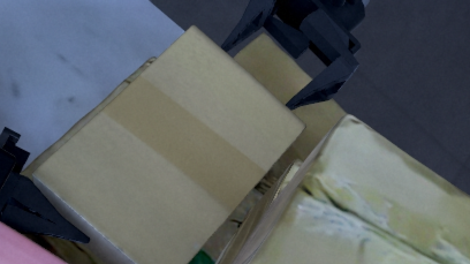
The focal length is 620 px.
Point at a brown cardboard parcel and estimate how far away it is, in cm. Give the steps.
Pixel: (192, 122)
Edges: (106, 104), (230, 215)
Span in pixels = sqrt((230 - 106)^2 + (215 - 104)^2) = 166 px
Actual span ≈ 13.9 cm
Distance = focal length * actual span / span in pixels = 620 * 13.9 / 166 = 51.9 cm
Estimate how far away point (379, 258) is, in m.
0.347
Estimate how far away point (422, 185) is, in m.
0.377
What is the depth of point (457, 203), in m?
0.380
